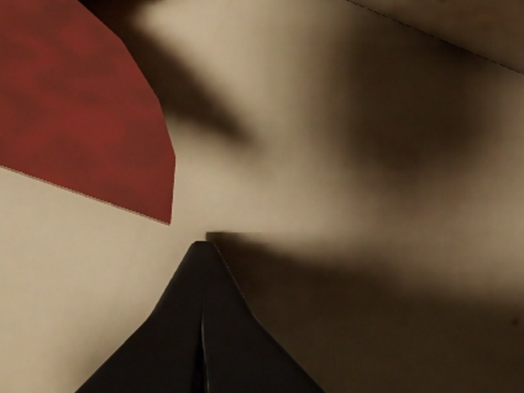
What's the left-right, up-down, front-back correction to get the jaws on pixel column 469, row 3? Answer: Right 4.5 centimeters, then up 5.4 centimeters, then forward 0.7 centimeters
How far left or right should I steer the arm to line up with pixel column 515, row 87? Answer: Right 6.9 centimeters
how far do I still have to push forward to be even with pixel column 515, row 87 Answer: 2.6 centimeters
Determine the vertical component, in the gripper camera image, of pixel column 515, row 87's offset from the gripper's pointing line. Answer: Up 2.9 centimeters
